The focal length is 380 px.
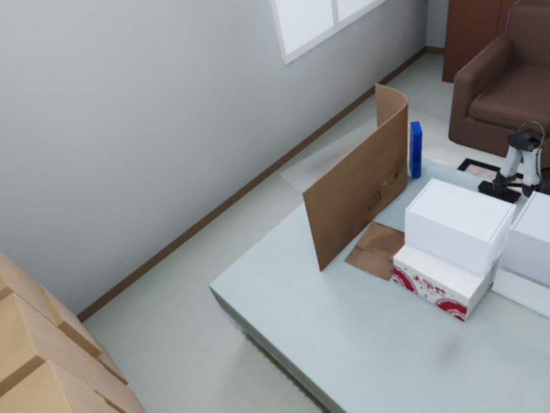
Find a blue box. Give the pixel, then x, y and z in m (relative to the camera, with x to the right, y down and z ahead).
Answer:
(416, 142), at (0.779, -0.353, 2.079)

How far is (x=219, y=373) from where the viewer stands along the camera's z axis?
2184mm

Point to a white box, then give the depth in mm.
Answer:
(446, 231), 1491 mm

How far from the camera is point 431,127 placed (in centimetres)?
338.6

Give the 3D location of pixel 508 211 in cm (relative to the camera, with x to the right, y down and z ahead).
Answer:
(89.9, 1.8, 145.6)

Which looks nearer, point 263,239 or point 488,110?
point 263,239

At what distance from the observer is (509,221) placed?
1.50 metres

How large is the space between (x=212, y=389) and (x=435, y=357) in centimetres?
124.5

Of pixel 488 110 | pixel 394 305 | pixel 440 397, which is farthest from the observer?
pixel 488 110

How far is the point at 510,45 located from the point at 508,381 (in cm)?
263.8

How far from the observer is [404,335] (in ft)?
5.26

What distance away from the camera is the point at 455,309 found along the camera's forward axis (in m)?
1.57

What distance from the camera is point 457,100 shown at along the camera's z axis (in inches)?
113.70

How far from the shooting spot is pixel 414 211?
1.56m

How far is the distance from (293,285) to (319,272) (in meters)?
0.14

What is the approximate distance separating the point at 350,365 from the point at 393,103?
1343 millimetres

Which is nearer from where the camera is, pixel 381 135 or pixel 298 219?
pixel 381 135

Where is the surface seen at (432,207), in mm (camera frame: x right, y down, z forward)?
(646, 4, 1551)

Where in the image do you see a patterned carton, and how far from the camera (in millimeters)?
(437, 290), 1584 millimeters

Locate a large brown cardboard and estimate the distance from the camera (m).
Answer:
(339, 224), 1.866 m

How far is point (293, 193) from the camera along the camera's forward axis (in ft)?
10.39
